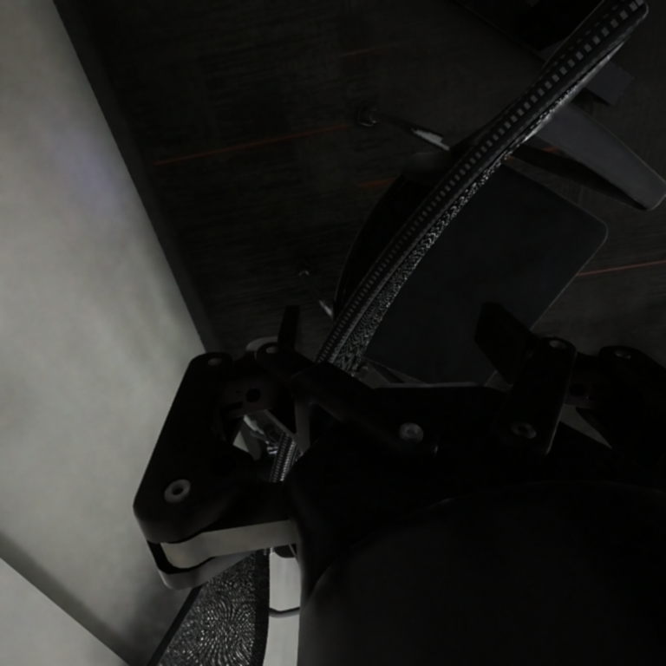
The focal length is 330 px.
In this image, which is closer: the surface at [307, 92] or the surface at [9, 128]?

surface at [9, 128]

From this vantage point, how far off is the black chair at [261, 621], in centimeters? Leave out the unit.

94.9

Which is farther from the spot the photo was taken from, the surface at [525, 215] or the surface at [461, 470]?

surface at [525, 215]

